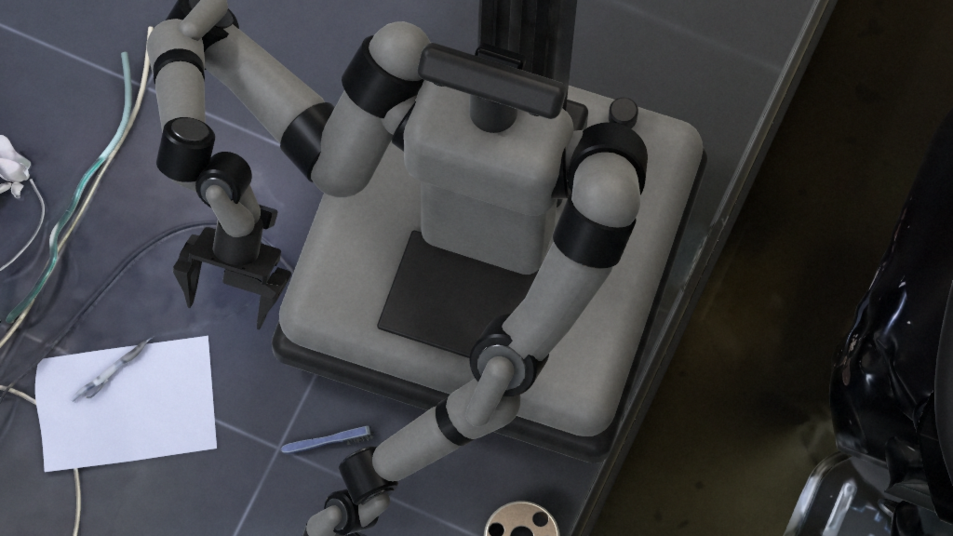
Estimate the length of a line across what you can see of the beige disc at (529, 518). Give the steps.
Physical size: about 8.8 cm
Endpoints: (489, 518), (553, 518)
Apparent size = 553 - 489 = 64 px
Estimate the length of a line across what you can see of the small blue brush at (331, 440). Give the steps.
Physical size: about 12.9 cm
Endpoints: (282, 451), (373, 432)
Apparent size = sqrt((373 - 282)^2 + (451 - 432)^2) = 93 px
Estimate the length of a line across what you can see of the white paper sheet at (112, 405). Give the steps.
Physical size: about 24.2 cm
Endpoints: (38, 416), (212, 392)
Apparent size = sqrt((212 - 38)^2 + (416 - 392)^2) = 176 px
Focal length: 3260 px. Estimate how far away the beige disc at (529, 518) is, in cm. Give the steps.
Distance = focal length * physical size / apparent size = 3260 * 8.8 / 64 = 448.3 cm
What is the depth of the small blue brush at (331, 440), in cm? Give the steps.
Distance = focal length * physical size / apparent size = 3260 * 12.9 / 93 = 452.2 cm
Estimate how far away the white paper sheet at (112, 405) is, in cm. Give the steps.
Distance = focal length * physical size / apparent size = 3260 * 24.2 / 176 = 448.2 cm
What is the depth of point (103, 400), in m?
4.529
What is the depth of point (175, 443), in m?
4.510
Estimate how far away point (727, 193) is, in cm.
466.0
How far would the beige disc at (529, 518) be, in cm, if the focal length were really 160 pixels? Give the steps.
Distance = focal length * physical size / apparent size = 160 * 8.8 / 64 = 22.0 cm
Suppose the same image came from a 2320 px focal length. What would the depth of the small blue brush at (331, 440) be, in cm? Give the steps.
Distance = focal length * physical size / apparent size = 2320 * 12.9 / 93 = 321.8 cm
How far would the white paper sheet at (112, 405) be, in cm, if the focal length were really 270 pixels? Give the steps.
Distance = focal length * physical size / apparent size = 270 * 24.2 / 176 = 37.1 cm
